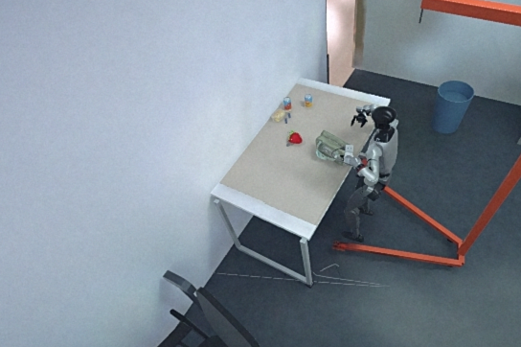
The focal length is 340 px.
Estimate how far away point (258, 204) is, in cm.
227.8
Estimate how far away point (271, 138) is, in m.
2.616
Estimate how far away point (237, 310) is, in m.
2.660
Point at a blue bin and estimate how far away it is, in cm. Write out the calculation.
Pixel: (453, 96)
Edges: (435, 99), (464, 113)
Size in pixels = √((464 − 435)² + (113 − 99)²) = 32 px
Physical size ≈ 28.9 cm
Depth = focal length × physical size ÷ size in pixels = 340 × 28.9 ÷ 32 = 307.1 cm
